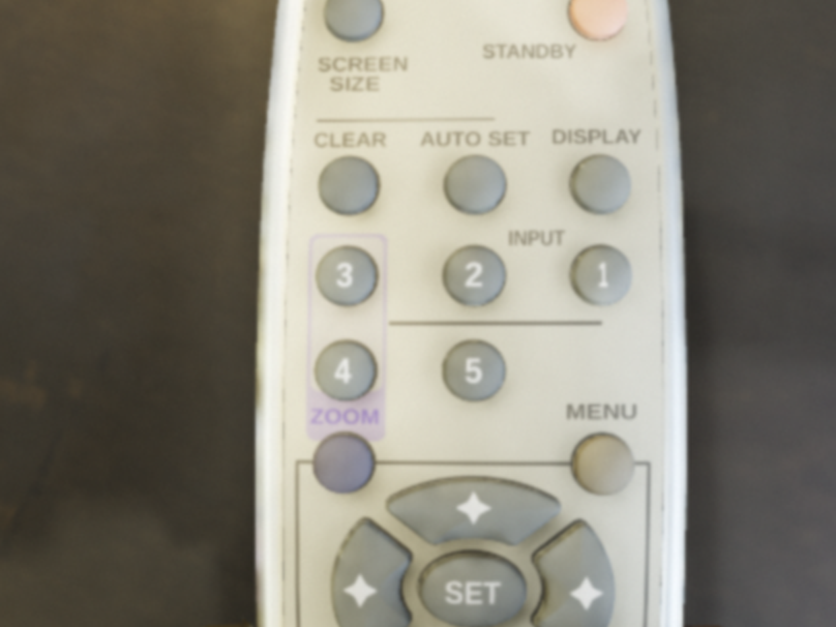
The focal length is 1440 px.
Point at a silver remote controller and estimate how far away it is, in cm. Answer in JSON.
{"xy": [480, 618], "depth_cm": 15.3}
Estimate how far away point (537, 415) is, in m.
0.16
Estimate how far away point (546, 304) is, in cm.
16.0
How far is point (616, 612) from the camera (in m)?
0.16
